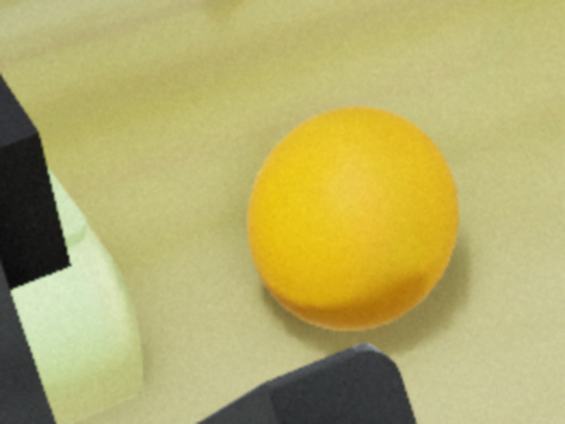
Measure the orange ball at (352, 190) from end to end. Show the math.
Physical size ≈ 4.6 cm
Endpoints: (352, 106), (352, 330)
Size in the image = 330 - 106 = 224 px
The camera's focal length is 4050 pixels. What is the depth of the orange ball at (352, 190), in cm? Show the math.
Depth = focal length × physical size / size in the image = 4050 × 4.6 / 224 = 83.2 cm
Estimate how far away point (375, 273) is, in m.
0.827
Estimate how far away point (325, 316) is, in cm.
83.6
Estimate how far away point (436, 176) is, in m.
0.834
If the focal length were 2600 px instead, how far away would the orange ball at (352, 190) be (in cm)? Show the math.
Depth = focal length × physical size / size in the image = 2600 × 4.6 / 224 = 53.4 cm
